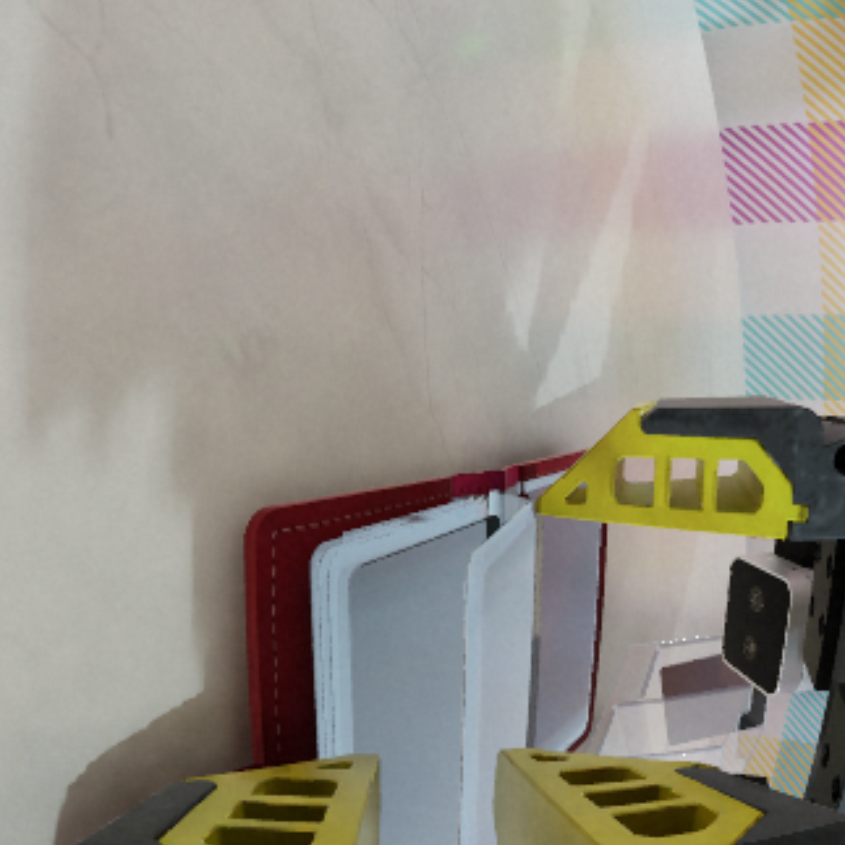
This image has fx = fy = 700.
Are my finger tips less than 0.1 m off from the surface at <668, 569>? Return a boolean. -> False
